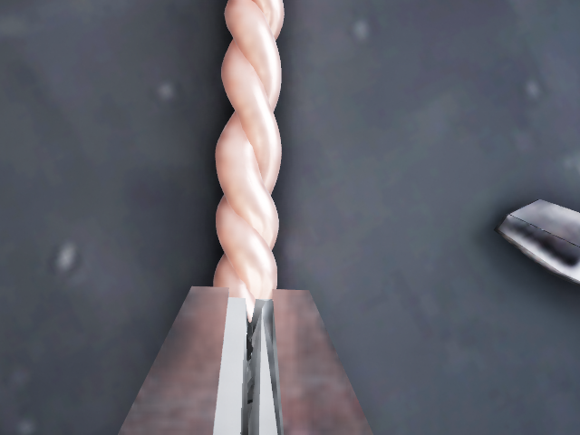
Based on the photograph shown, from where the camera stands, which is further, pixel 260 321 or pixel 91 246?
pixel 91 246

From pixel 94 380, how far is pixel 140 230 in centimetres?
2.8

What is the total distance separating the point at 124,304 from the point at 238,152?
0.035 m

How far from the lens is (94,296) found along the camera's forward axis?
0.110m

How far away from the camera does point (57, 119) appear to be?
0.113 metres

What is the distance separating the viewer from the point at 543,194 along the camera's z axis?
4.68 inches

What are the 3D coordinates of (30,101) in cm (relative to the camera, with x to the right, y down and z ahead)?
(-4.9, -2.2, 11.3)

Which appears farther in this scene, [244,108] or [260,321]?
[244,108]

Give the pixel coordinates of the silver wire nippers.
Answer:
(543, 246)

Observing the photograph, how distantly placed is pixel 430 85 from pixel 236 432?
3.64 inches

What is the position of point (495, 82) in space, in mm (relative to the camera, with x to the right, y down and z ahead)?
(41, -27, 120)

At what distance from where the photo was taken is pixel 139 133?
0.374 ft

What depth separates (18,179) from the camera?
112mm

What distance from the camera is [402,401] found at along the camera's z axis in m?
0.113

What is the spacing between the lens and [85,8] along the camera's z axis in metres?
0.116

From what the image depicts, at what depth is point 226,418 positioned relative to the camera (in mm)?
45

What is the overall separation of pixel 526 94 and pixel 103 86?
0.084m

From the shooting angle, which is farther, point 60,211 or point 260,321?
point 60,211
